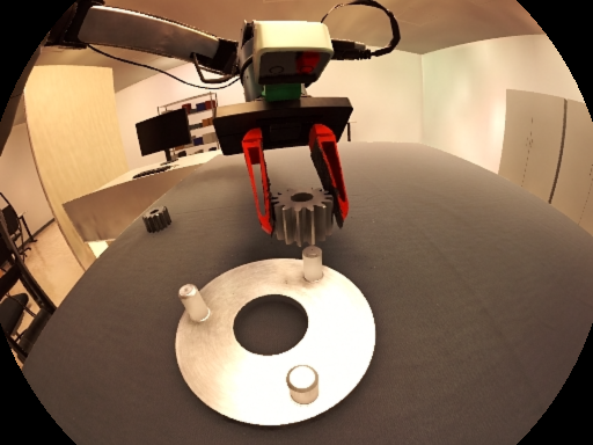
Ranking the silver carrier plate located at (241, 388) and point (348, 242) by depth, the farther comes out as point (348, 242).
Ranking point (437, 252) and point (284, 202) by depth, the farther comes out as point (437, 252).
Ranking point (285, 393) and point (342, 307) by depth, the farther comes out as point (342, 307).
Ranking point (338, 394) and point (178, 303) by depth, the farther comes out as point (178, 303).
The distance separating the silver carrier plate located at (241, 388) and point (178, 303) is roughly 10.0 centimetres.
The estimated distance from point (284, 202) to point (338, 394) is 11.8 centimetres.
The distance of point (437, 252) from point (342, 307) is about 12.6 centimetres.
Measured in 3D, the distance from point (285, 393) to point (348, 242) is 15.8 centimetres.
